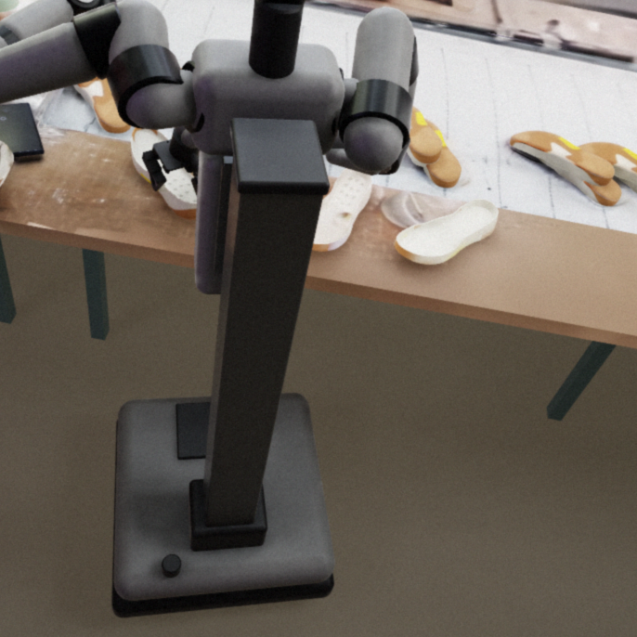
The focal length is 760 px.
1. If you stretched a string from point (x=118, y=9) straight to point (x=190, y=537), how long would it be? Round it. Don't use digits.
one hundred seven centimetres
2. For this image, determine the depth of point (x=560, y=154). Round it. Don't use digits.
one hundred eighty-one centimetres
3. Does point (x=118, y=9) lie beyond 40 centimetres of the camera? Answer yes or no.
yes
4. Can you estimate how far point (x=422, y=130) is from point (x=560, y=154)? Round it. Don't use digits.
thirty-four centimetres
